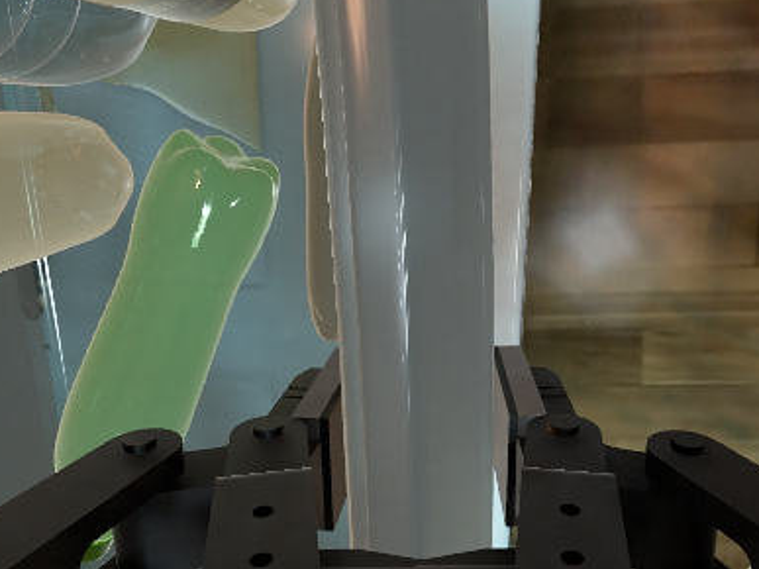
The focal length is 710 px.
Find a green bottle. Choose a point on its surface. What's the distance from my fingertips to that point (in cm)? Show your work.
Where the fingertips would meet: pixel (425, 398), depth ≈ 15.3 cm
Green bottle: pixel (224, 203), depth ≈ 29.5 cm
Forward = object depth − fingertip depth = 29.5 − 15.3 = 14.2 cm
Right of the fingertips ≈ -8.7 cm
Down from the fingertips ≈ -5.9 cm
Distance = √(forward² + right² + down²) = √(14.2² + (-8.7)² + (-5.9)²) = 17.7 cm
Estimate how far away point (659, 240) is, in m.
0.45
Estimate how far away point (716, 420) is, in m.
0.47
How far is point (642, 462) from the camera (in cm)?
11.4
